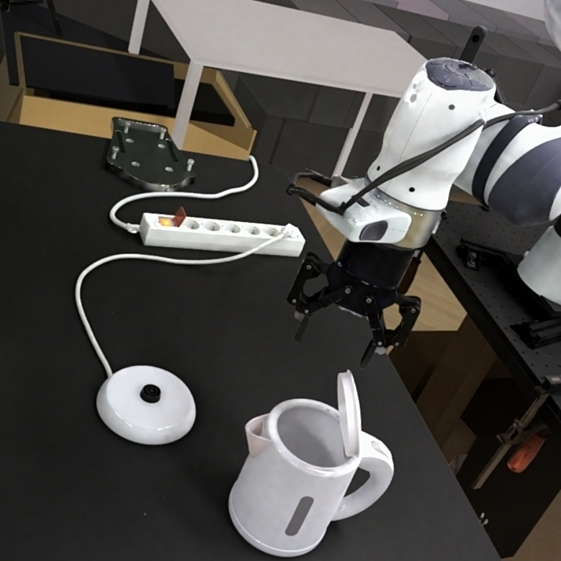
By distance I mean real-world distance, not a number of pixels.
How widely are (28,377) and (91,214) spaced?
1.473 feet

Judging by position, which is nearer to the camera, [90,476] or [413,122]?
[413,122]

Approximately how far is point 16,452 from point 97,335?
257 millimetres

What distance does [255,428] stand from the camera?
92.7 cm

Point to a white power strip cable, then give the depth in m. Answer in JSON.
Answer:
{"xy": [117, 205], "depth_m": 1.470}

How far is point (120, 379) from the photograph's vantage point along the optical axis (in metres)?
1.081

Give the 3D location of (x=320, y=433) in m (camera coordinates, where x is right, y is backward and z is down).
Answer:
(0.052, -1.002, 0.199)

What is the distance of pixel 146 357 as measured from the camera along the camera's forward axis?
117.0 centimetres

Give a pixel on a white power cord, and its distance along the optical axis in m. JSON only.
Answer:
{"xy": [86, 271], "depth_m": 1.279}

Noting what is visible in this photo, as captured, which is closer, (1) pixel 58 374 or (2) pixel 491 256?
(1) pixel 58 374

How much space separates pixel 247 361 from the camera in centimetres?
123.7

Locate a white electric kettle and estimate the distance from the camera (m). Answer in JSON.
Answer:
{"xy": [297, 515], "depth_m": 0.910}

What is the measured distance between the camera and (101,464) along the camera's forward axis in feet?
3.224

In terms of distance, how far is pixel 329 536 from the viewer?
100.6 cm

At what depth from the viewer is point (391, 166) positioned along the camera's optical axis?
758 millimetres

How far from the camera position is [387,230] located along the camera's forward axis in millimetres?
764

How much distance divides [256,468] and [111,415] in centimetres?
22.9

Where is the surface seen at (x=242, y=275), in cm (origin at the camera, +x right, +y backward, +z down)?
(-7.1, -143.2, -0.9)

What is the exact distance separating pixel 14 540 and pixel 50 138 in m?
0.966
